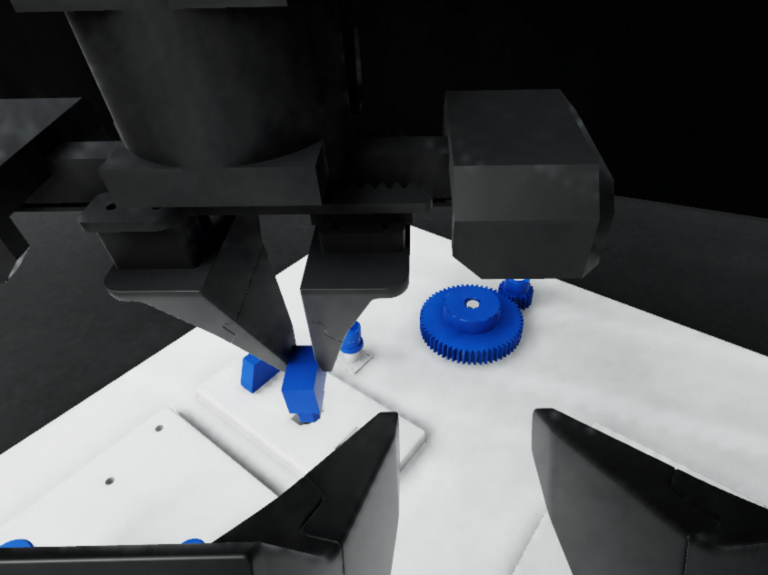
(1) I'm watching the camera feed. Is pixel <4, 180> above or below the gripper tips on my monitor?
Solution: Above
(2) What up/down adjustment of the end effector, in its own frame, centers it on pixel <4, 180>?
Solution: Up 54 mm
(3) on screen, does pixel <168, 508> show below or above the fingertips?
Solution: Below
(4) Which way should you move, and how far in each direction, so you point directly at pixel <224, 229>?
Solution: Left 69 mm, up 39 mm
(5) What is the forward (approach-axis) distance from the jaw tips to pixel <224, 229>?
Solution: 54 mm
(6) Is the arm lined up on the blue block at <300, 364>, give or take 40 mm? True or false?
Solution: False
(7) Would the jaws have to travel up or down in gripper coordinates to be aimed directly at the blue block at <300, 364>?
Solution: Down
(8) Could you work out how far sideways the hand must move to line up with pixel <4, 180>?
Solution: Left 111 mm
